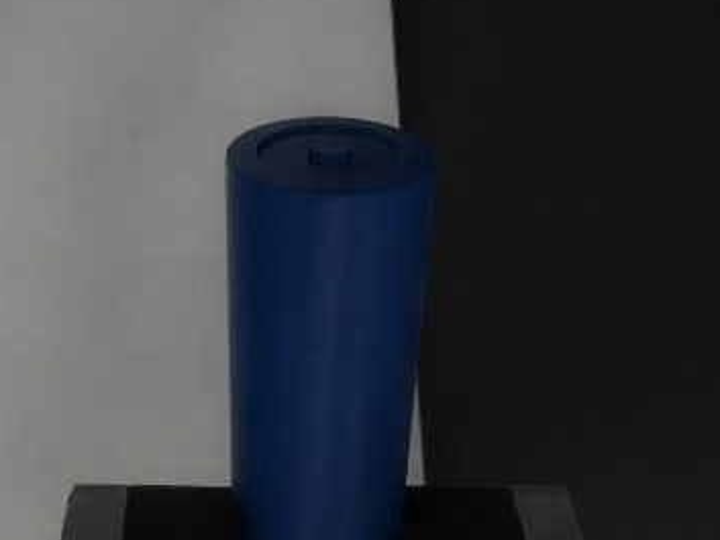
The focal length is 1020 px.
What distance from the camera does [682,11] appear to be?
0.430 ft

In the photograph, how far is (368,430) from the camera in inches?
3.00

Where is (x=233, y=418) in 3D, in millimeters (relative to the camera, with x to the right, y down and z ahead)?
(-10, 12, 80)

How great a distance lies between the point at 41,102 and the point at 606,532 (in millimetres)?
130

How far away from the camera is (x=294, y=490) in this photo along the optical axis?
78mm

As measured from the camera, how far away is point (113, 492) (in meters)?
0.084

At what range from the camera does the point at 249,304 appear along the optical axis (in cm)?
7.2

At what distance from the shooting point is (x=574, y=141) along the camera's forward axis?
14.3 centimetres

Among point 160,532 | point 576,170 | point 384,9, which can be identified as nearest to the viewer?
point 160,532

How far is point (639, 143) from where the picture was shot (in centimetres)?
14.3

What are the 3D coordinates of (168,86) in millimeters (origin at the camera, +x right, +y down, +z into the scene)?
(-25, -24, 132)

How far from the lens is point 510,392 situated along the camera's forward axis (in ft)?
0.570

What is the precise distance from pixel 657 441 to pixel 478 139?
6.9 cm

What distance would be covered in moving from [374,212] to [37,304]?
0.104 meters

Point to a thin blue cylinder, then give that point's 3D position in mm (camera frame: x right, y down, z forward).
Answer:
(335, 229), at (-2, -3, 67)

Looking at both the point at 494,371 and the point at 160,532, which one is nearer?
the point at 160,532

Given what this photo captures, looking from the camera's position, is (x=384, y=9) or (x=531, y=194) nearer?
(x=384, y=9)

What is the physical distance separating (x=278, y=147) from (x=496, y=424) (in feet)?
0.375
